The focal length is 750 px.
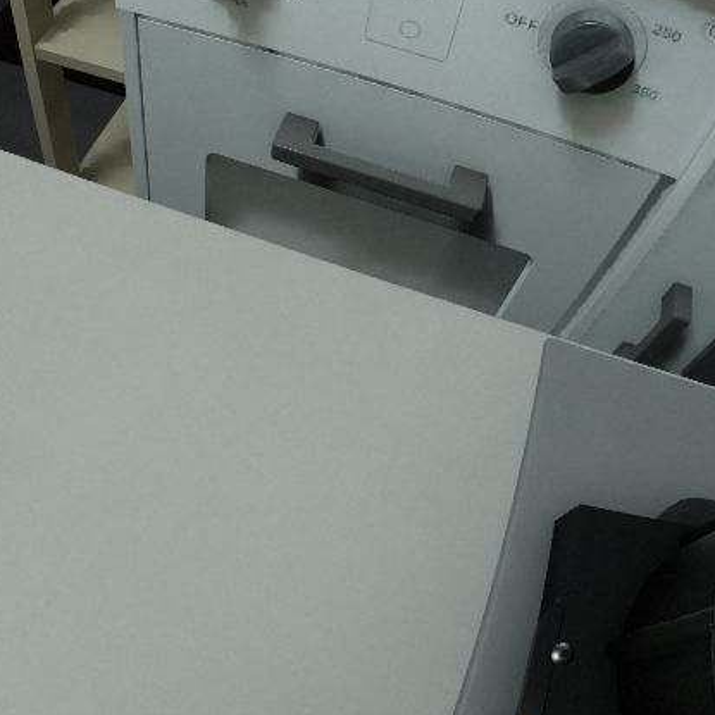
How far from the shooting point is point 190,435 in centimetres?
26.1

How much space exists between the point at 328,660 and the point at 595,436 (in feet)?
0.42

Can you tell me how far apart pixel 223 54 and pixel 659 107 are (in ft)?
0.76

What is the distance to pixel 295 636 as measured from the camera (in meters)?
0.24

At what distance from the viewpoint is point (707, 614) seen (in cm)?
17.8

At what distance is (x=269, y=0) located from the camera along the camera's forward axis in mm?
336

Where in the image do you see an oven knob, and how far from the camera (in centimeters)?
[595, 54], 29.8 centimeters

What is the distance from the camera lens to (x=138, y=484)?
249mm

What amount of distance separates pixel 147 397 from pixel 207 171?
0.808ft

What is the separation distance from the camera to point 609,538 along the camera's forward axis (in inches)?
9.50

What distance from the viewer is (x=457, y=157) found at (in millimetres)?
398

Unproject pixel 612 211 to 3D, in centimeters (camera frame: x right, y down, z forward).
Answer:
(14.4, -7.5, 40.1)

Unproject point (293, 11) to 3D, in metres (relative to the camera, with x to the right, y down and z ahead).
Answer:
(-0.028, -0.168, 0.339)

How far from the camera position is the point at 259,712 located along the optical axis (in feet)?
0.73

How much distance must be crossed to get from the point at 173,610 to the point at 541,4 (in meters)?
0.28
